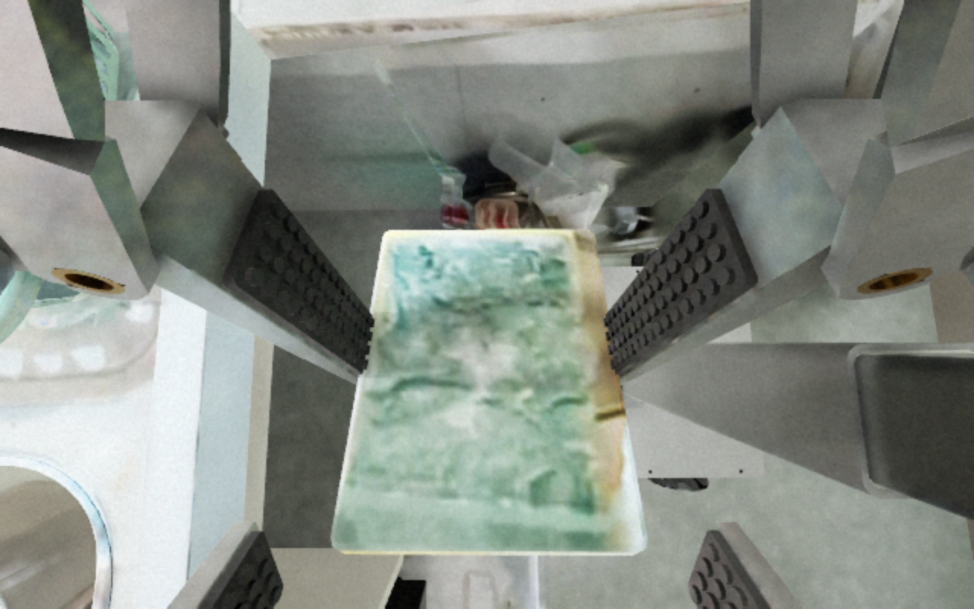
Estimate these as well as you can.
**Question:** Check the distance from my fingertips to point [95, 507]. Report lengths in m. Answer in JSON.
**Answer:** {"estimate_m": 0.402}

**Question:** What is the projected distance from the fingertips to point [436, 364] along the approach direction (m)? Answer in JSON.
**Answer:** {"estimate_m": 0.027}

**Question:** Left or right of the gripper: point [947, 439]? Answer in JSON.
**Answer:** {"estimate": "right"}

